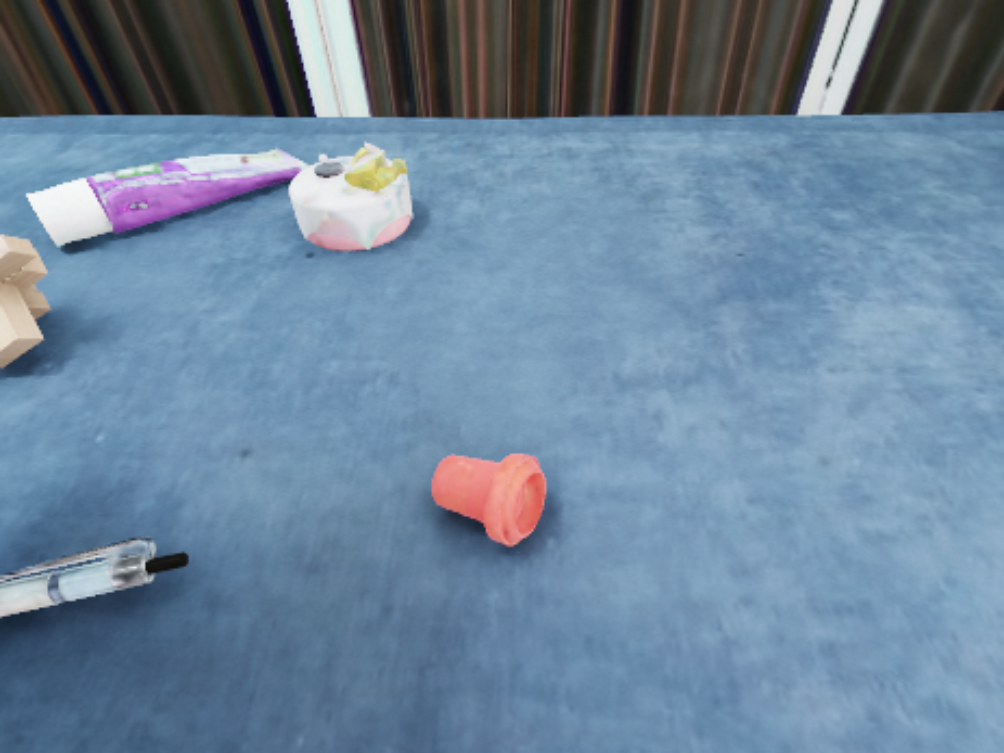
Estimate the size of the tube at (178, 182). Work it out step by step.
Real size ≈ 13.1 cm
Endpoints: (100, 205), (286, 152)
Apparent size = √((286 − 100)² + (205 − 152)²) = 193 px
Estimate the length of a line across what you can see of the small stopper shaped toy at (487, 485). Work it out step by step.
Real size ≈ 3.9 cm
Endpoints: (441, 462), (540, 511)
Apparent size = √((540 − 441)² + (511 − 462)²) = 110 px
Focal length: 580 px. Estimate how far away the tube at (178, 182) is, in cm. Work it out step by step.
Distance from the camera = focal length × real size / apparent size = 580 × 13.1 / 193 = 39.4 cm
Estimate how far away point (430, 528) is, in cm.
20.9
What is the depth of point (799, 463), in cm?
22.5
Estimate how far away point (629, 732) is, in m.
0.161
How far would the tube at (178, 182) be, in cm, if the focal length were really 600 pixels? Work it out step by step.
Distance from the camera = focal length × real size / apparent size = 600 × 13.1 / 193 = 40.7 cm
